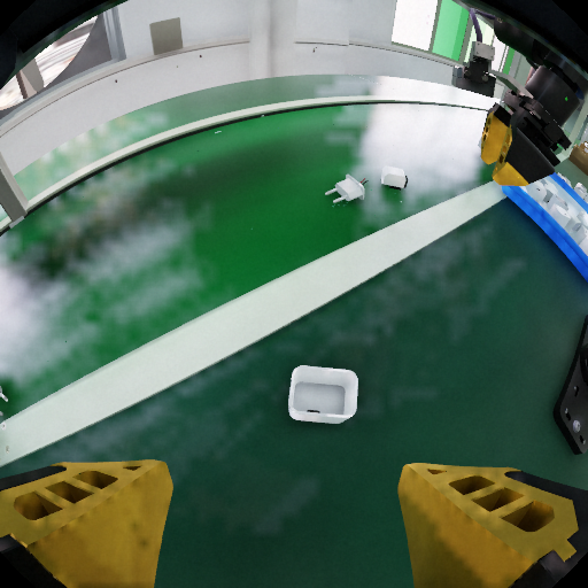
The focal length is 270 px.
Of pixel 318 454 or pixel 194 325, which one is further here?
pixel 194 325

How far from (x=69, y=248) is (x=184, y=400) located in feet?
0.882

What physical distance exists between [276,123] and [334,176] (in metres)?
0.228

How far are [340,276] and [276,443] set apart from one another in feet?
0.473

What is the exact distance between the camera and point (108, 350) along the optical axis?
0.632ft

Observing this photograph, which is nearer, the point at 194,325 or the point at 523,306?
the point at 194,325

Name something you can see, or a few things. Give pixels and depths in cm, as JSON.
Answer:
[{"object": "white adapter shell", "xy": [337, 393], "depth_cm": 17.4}, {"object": "white adapter plug", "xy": [351, 192], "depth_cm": 29.4}, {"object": "blue tray", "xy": [548, 222], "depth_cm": 27.7}]

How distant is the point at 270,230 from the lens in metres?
0.274

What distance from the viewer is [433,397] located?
0.566ft

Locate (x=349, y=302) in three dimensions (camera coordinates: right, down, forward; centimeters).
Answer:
(4.6, 0.7, 21.8)

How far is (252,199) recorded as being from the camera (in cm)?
30.5

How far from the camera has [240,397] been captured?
173 mm

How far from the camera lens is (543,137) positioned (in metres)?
0.143

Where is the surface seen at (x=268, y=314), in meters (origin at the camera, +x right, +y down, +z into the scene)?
(-0.020, 0.016, 0.207)

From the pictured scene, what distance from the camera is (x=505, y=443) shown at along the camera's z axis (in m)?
0.145

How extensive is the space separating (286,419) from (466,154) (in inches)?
23.92

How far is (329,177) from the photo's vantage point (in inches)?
13.27

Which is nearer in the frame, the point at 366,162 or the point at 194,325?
the point at 194,325
